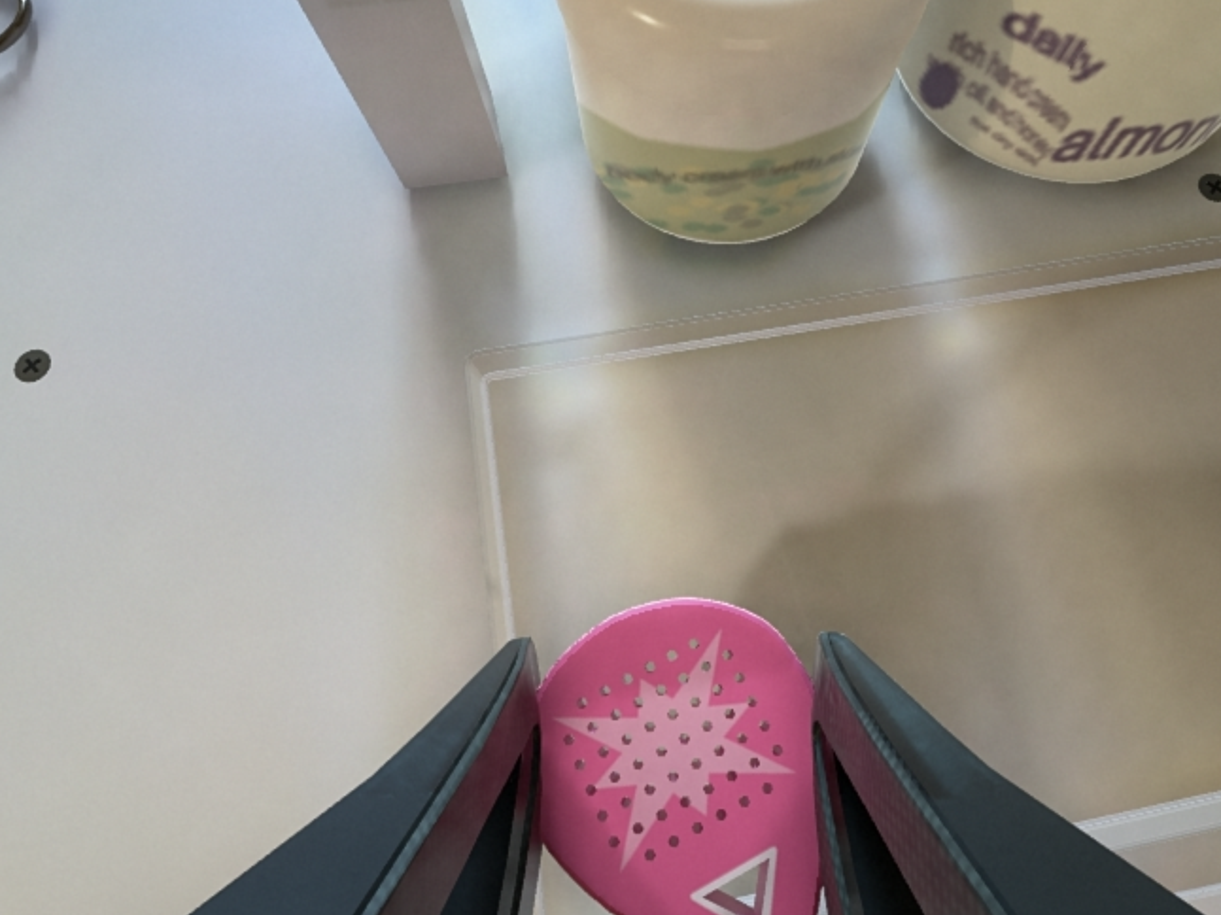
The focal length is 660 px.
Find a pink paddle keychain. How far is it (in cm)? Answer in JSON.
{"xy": [654, 885], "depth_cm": 8.8}
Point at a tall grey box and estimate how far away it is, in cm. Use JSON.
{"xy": [433, 121], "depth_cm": 14.2}
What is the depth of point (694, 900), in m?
0.087
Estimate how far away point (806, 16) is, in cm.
10.3
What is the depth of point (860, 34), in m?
0.106
